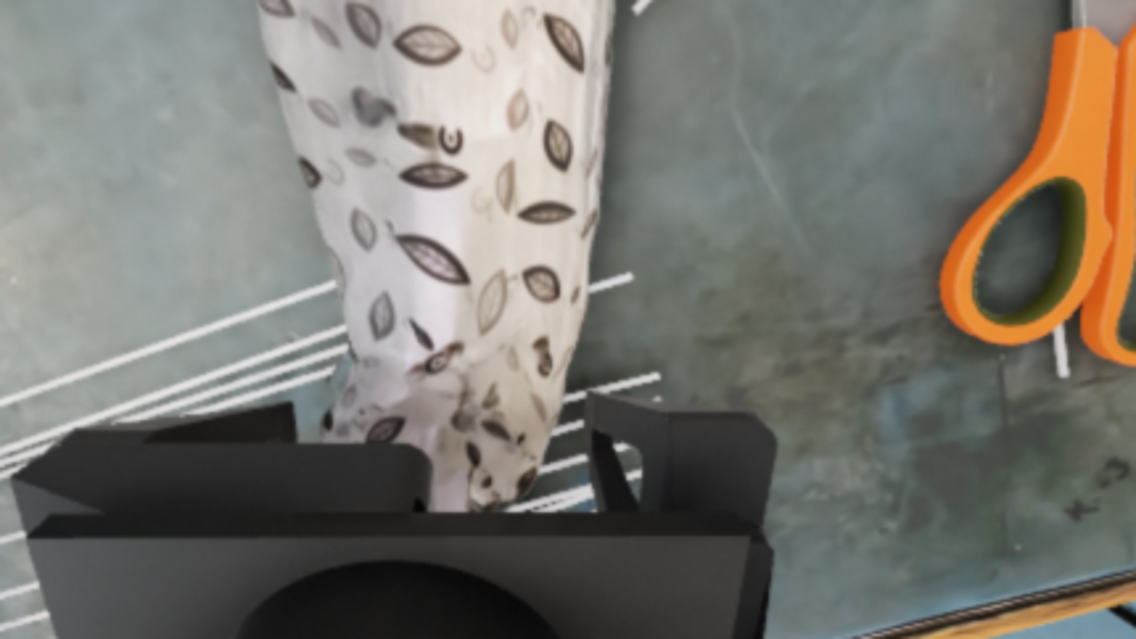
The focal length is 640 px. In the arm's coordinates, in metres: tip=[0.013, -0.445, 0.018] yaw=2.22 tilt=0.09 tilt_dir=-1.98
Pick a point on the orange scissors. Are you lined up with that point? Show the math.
Orange scissors: pixel (1108, 122)
Where the gripper would land: (446, 391)
Gap right in the picture ≈ 0.187 m
Gap up in the picture ≈ 0.086 m
Picture right, in the arm's axes = (cos(yaw), sin(yaw)) = (cos(2.22), sin(2.22)) = (-0.605, 0.797)
Picture up, in the arm's axes = (-sin(yaw), cos(yaw)) = (-0.797, -0.605)
Move = gap right * picture right + gap up * picture up = 0.187 * (-0.605, 0.797) + 0.086 * (-0.797, -0.605) = (-0.182, 0.097) m
Goal = tip + move = (0.013, -0.445) + (-0.182, 0.097) = (-0.169, -0.348) m
Length of the move = sqrt((-0.182)^2 + 0.097^2) = 0.206 m
Lined up (within 0.02 m)? 0.206 >= 0.02, so no
